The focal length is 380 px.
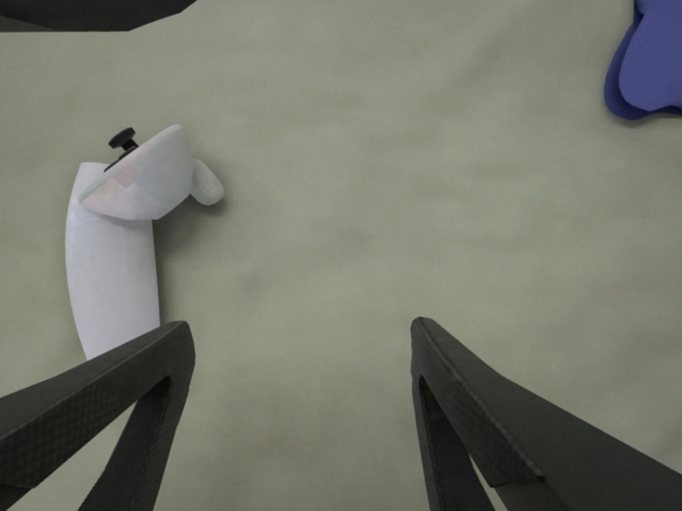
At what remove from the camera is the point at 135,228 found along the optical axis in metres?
0.17

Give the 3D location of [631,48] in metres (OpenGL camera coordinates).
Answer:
(0.153, 0.109, -0.198)

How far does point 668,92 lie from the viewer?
0.647 feet

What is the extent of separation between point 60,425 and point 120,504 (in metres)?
0.03

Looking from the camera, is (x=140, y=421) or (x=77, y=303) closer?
(x=140, y=421)

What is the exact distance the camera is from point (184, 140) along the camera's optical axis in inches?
6.45

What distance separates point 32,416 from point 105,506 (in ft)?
0.12

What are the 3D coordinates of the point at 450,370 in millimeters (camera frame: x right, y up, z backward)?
(20, -21, -67)

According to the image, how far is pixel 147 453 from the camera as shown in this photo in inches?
3.20

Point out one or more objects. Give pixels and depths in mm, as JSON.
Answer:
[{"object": "white vr controller", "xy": [96, 240], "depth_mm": 161}]

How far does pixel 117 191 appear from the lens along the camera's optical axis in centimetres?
14.7

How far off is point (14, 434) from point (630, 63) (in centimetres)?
27.4

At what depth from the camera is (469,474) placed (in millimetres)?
79

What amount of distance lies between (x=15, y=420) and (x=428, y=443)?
7.4 cm

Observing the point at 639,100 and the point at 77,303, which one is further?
the point at 639,100

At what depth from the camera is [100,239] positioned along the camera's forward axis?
0.16m

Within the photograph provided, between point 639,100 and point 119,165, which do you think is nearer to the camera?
point 119,165

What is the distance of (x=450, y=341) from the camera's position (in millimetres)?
82
